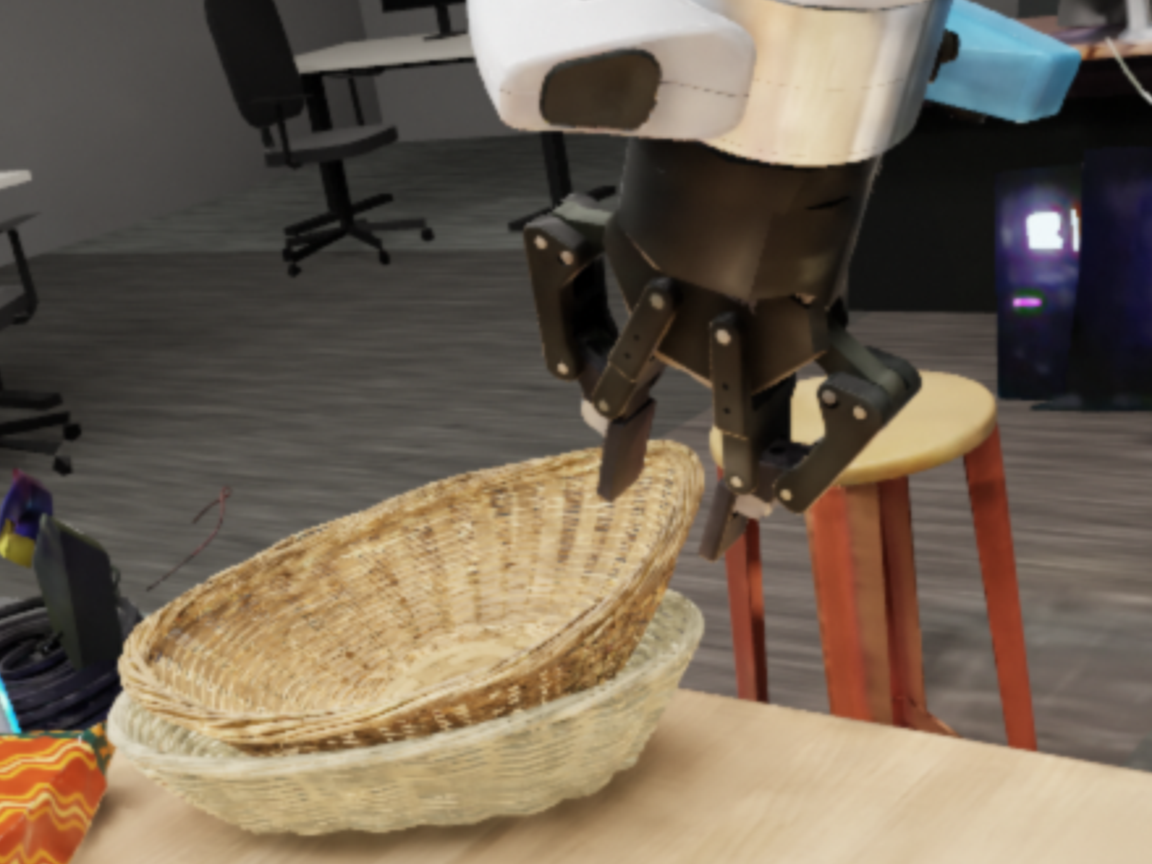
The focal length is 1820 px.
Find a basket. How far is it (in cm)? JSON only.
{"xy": [519, 679], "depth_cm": 63.1}
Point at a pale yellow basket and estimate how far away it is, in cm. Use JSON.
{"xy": [428, 789], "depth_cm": 65.7}
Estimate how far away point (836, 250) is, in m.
0.534
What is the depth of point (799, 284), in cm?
53.3
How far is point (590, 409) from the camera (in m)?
0.630
